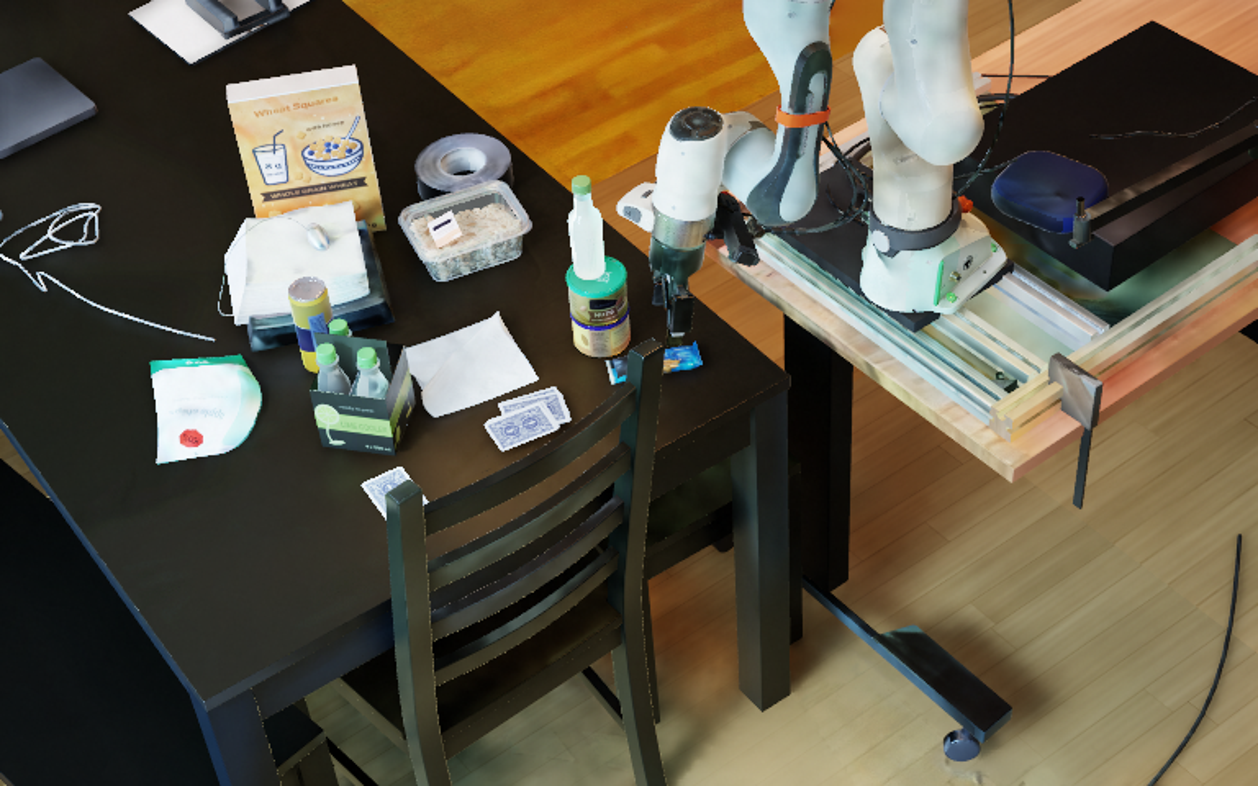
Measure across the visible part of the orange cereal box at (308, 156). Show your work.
Actual size ≈ 19.5 cm
Opposite edges: (244, 169), (370, 144)
Size in the image = √((370 − 244)² + (169 − 144)²) = 128 px
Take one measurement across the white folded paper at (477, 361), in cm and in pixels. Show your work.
Actual size ≈ 15.7 cm
Opposite edges: (419, 385), (517, 346)
Size in the image = √((517 − 419)² + (385 − 346)²) = 105 px
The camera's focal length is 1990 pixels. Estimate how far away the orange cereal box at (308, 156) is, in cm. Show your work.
Depth = focal length × actual size / size in the image = 1990 × 19.5 / 128 = 303.2 cm
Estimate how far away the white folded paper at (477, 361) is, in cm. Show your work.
Depth = focal length × actual size / size in the image = 1990 × 15.7 / 105 = 297.6 cm
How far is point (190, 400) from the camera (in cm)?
286.9
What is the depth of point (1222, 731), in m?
3.25
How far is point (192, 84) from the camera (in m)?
3.50
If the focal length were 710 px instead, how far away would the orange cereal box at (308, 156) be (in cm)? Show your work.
Depth = focal length × actual size / size in the image = 710 × 19.5 / 128 = 108.2 cm
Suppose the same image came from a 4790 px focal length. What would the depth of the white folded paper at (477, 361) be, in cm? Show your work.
Depth = focal length × actual size / size in the image = 4790 × 15.7 / 105 = 716.2 cm
